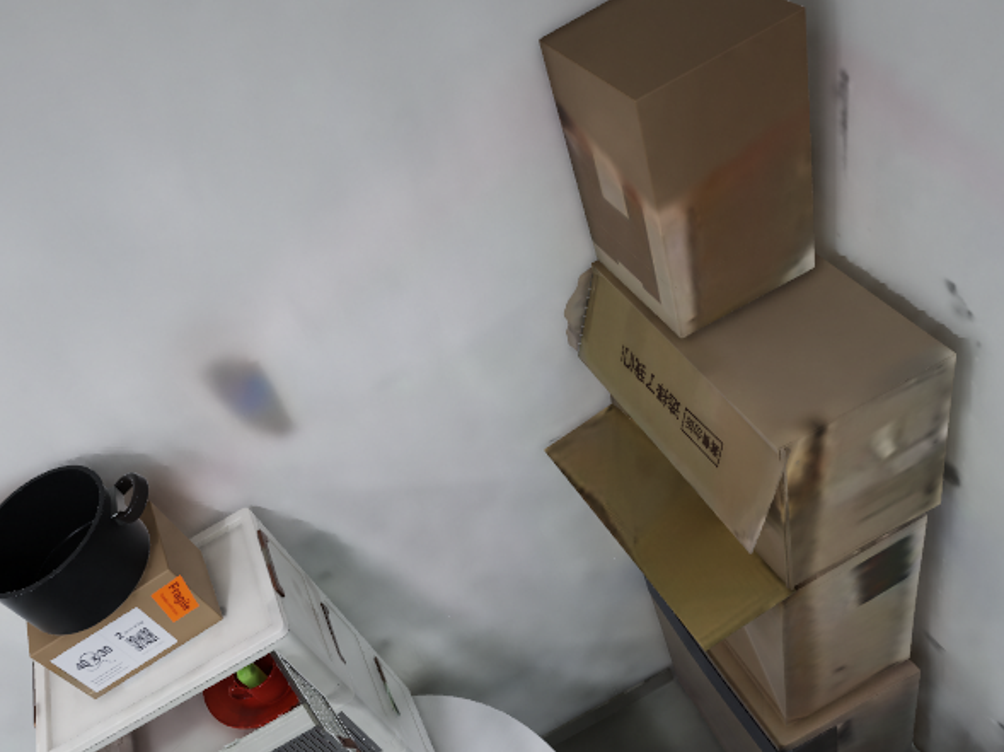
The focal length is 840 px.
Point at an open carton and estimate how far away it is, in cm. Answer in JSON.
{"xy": [858, 425], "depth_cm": 115.2}
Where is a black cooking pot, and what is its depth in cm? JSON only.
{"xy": [89, 541], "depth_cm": 123.3}
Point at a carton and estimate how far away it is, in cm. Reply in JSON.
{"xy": [718, 62], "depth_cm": 102.6}
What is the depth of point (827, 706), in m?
1.73
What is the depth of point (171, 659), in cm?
142.9
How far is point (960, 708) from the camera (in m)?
1.82
